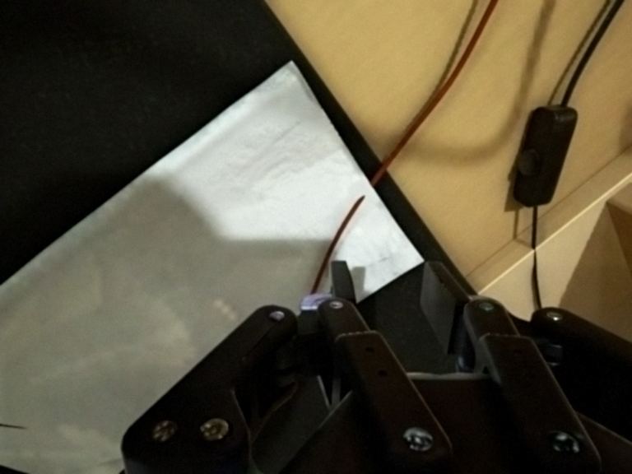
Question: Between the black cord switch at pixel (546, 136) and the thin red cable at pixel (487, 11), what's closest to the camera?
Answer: thin red cable

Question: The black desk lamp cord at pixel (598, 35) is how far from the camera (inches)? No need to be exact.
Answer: 8

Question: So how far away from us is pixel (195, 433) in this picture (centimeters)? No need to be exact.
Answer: 7

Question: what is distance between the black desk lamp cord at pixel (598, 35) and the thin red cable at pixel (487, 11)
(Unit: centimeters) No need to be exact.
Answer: 8

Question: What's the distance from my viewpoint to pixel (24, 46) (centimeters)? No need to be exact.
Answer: 15

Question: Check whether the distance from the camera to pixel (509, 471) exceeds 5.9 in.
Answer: No

